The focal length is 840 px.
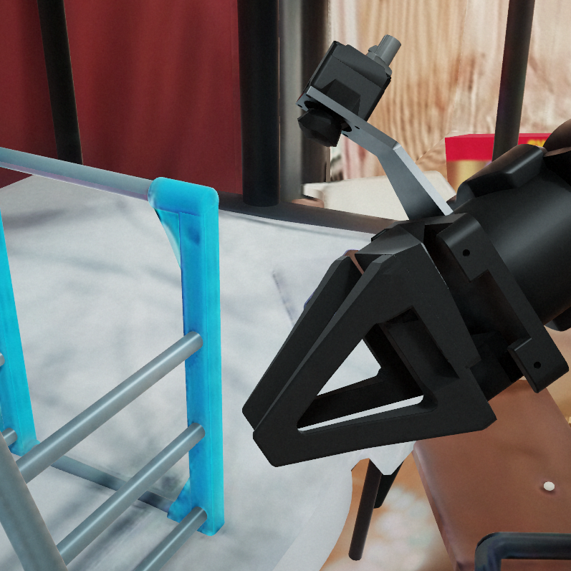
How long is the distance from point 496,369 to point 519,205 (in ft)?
0.199

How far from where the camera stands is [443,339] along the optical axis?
279mm

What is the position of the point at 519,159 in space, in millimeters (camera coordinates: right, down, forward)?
(87, -47, 313)

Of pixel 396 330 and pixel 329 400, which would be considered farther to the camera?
pixel 329 400

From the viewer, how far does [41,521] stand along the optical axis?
0.925 ft

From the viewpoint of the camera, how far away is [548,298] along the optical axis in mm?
306

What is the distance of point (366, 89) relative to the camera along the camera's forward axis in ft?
1.003

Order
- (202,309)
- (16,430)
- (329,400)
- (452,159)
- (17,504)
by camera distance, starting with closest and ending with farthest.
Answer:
(17,504) < (329,400) < (202,309) < (16,430) < (452,159)

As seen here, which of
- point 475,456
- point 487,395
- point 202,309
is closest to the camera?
point 487,395

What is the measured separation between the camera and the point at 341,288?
346 mm

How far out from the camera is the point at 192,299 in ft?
1.659

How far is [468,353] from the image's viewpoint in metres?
0.281

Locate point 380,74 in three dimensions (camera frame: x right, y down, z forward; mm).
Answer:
(34, -77, 305)

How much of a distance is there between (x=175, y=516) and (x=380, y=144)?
0.373 metres

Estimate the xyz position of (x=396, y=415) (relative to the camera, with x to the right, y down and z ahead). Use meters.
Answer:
(0.039, 0.045, 0.291)

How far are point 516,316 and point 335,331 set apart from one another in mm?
60

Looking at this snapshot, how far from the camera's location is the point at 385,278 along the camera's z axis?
276mm

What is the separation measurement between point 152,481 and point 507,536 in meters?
0.268

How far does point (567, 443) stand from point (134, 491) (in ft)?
1.669

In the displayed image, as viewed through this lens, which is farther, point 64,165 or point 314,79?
point 64,165

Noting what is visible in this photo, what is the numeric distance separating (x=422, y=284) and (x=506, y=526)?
51.7 centimetres

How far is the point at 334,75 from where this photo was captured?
0.304 metres

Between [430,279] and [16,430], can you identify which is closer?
[430,279]
